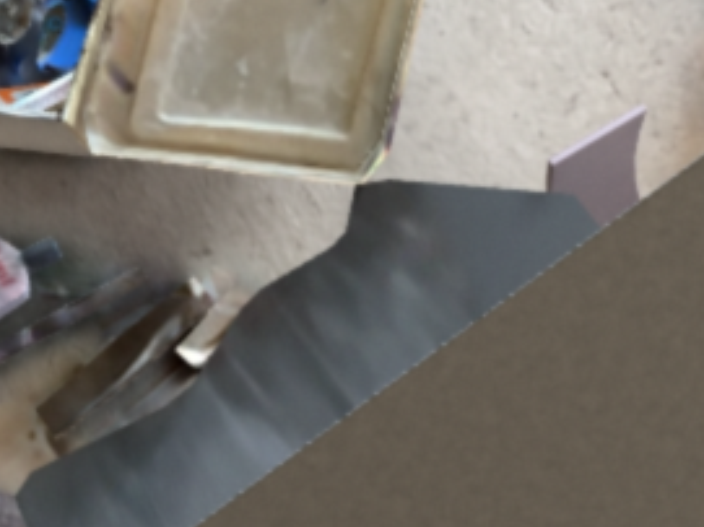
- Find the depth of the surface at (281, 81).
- Depth: 4.38 meters.
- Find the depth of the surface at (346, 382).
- Depth: 4.06 meters.
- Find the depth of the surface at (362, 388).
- Depth: 4.06 meters.
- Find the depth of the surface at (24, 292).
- Depth: 4.46 meters.
